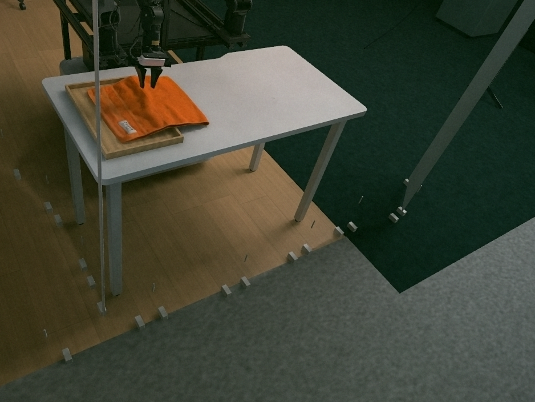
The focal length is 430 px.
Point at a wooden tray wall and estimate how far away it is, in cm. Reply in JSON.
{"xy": [141, 147], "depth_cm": 137.9}
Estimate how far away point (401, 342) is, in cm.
193.0
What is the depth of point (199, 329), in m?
1.81
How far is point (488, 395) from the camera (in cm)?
182.4
